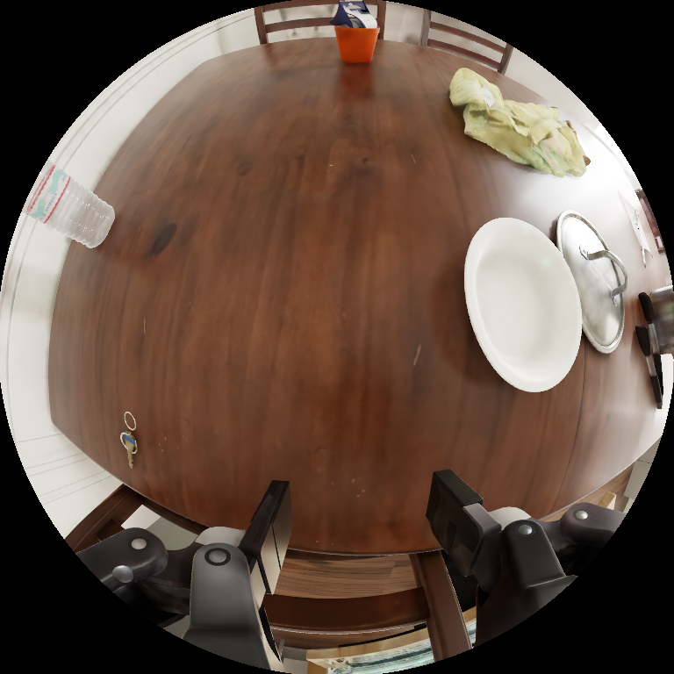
Q1. quick q: the white bowl located at x=519, y=274 under 32 centimetres from the cam?
A1. yep

Q2. Estimate how far from the lens point x=381, y=496 is. [cm]
A2. 15.0 centimetres

Q3. How long would a straight line from the silver pot lid located at x=595, y=283 to the clear water bottle located at x=103, y=217 be? [cm]
A3. 60.3 centimetres

Q4. Let me check the distance from point x=258, y=275 to the yellow-green cloth located at x=512, y=138. [cm]
A4. 34.9 centimetres

